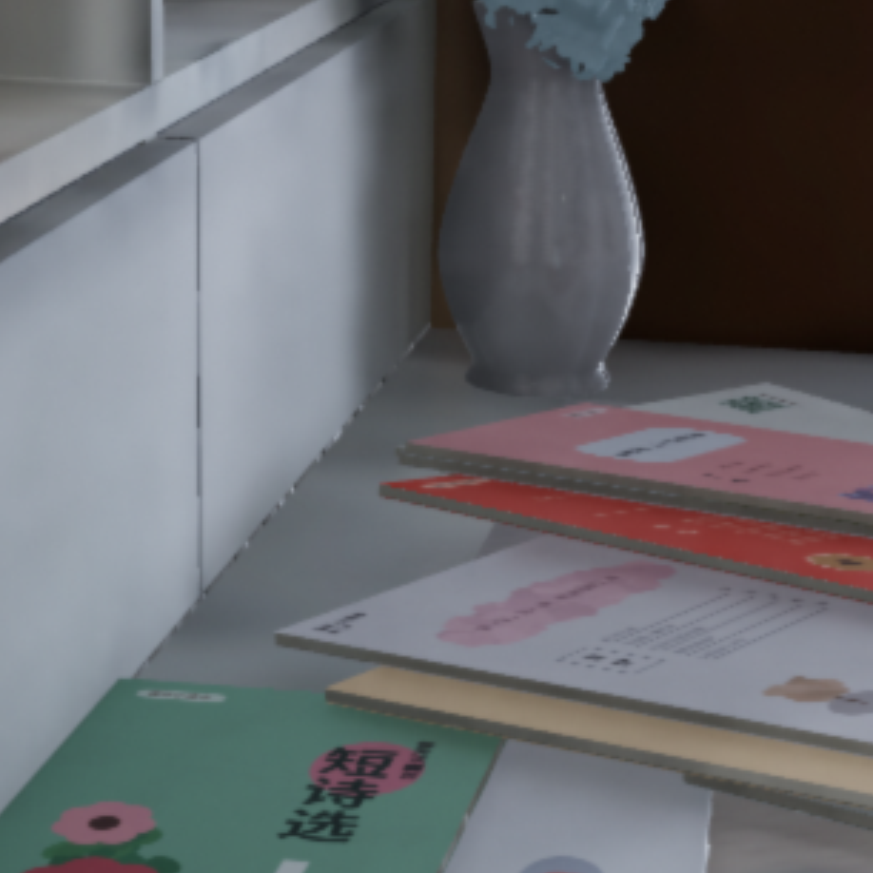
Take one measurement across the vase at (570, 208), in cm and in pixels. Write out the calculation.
Actual span ≈ 8.9 cm
Endpoints: (450, 190), (641, 219)
Apparent span = √((641 - 450)² + (219 - 190)²) = 193 px
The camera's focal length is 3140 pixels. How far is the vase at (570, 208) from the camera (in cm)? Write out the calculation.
Depth = focal length × actual span / apparent span = 3140 × 8.9 / 193 = 144.8 cm
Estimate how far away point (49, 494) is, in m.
0.95
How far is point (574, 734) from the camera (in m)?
0.96
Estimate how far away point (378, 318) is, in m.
1.47
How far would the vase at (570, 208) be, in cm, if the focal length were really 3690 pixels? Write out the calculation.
Depth = focal length × actual span / apparent span = 3690 × 8.9 / 193 = 170.2 cm
